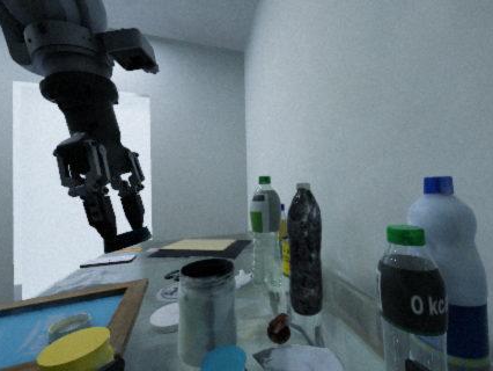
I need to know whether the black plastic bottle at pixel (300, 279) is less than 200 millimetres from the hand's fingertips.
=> No.
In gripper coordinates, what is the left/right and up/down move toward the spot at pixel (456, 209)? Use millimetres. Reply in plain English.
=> Aligning the claw with the spot at pixel (456, 209) in the gripper frame takes 214 millimetres to the right and 40 millimetres up.
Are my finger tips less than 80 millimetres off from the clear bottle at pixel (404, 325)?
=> No.
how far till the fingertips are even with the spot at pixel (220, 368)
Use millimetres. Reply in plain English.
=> About 137 millimetres, forward only.
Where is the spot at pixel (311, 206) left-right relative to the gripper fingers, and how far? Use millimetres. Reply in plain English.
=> 83 millimetres to the right, approximately.
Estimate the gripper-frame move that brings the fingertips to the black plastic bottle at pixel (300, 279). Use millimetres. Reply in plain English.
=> The hand-frame displacement from the fingertips to the black plastic bottle at pixel (300, 279) is 59 millimetres to the right, 112 millimetres down and 358 millimetres forward.
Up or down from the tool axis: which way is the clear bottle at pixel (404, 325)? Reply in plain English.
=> In the gripper's frame, the vertical direction toward the clear bottle at pixel (404, 325) is down.
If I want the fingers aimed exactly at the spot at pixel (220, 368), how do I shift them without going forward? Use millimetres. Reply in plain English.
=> Translate 47 millimetres to the left and 111 millimetres down.
